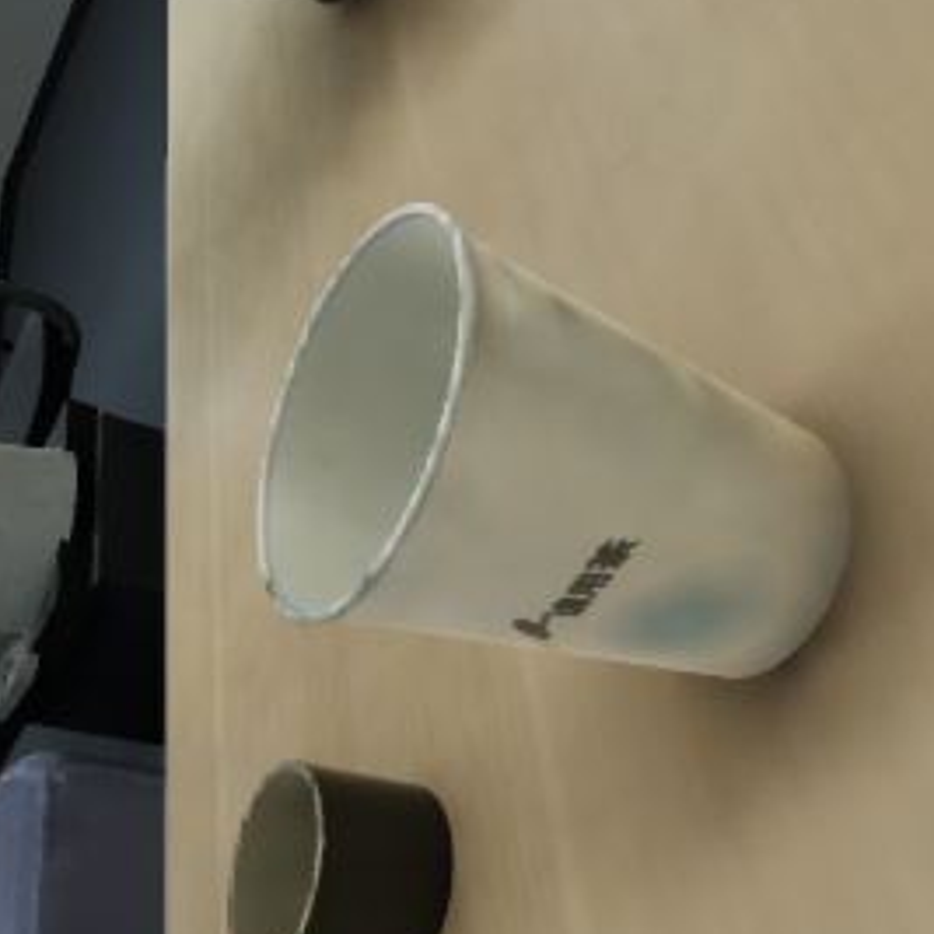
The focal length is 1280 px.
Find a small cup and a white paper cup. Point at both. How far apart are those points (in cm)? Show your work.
Small cup: pixel (316, 904), depth: about 30.8 cm
White paper cup: pixel (582, 456), depth: about 20.3 cm
Difference across the image: about 11.6 cm
Depth difference = 30.8 - 20.3 = 10.5 cm
Distance = sqrt(difference across the image^2 + depth difference^2) = sqrt(11.6^2 + 10.5^2) = 15.6 cm
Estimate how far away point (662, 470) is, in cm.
21.4
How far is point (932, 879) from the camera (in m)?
0.211
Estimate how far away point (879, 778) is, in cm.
22.5
